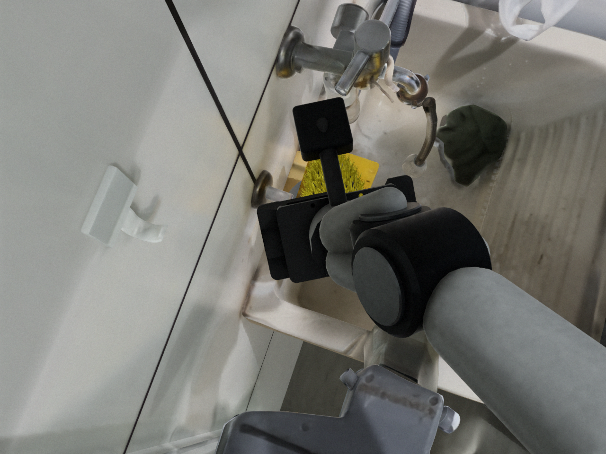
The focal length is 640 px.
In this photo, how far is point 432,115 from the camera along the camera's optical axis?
64.8cm

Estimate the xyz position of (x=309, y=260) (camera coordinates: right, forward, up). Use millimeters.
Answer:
(5, 531, -28)

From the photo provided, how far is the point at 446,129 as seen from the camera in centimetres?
105.0

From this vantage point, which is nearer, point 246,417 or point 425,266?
point 425,266

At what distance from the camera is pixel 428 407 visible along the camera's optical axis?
0.51 metres

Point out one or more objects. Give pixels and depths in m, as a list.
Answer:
- white plastic bag (554,13): 0.778 m
- dark green cloth (468,157): 1.019 m
- curved tube (416,163): 0.735 m

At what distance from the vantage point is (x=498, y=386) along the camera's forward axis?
0.29 metres

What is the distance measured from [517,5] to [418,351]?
0.45 m

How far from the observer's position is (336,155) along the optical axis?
502 millimetres

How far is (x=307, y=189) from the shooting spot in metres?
0.65

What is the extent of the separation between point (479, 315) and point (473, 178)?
2.439 feet

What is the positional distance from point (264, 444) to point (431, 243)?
10.30 inches

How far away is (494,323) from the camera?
30.3 centimetres

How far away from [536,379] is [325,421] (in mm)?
270

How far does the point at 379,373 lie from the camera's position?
1.716 ft

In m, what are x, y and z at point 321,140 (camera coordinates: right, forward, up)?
(0.014, 0.498, 0.067)

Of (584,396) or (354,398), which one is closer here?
(584,396)
